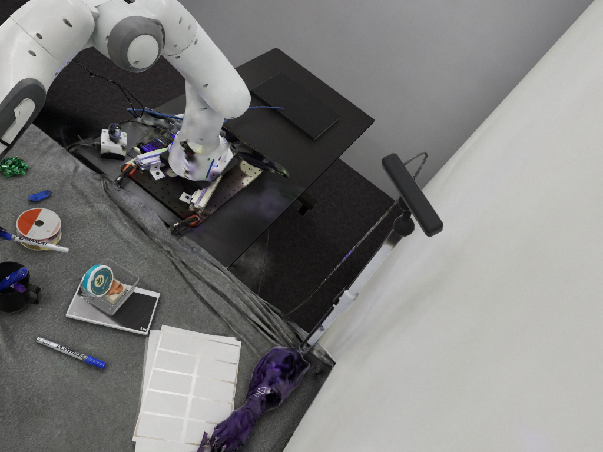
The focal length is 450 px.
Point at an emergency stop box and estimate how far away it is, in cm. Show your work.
Pixel: (118, 139)
Endpoints: (91, 142), (126, 142)
Apparent size = 126 − 91 = 35 px
Real size ≈ 10.4 cm
Depth = focal length × real size ÷ apparent size = 450 × 10.4 ÷ 35 = 133.7 cm
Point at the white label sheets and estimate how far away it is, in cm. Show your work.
Pixel: (185, 408)
Endpoints: (177, 449), (201, 333)
Apparent size = √((201 − 177)² + (449 − 333)²) = 118 px
Real size ≈ 27.9 cm
Depth = focal length × real size ÷ apparent size = 450 × 27.9 ÷ 118 = 106.4 cm
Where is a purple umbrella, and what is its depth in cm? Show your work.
Pixel: (261, 396)
Endpoints: (210, 447), (298, 351)
Apparent size = √((298 − 210)² + (447 − 351)²) = 130 px
Real size ≈ 30.9 cm
Depth = focal length × real size ÷ apparent size = 450 × 30.9 ÷ 130 = 107.0 cm
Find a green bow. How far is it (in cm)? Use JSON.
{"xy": [15, 166], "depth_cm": 124.3}
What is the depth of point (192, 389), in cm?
109.7
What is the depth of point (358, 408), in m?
0.711
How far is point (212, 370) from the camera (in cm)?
114.3
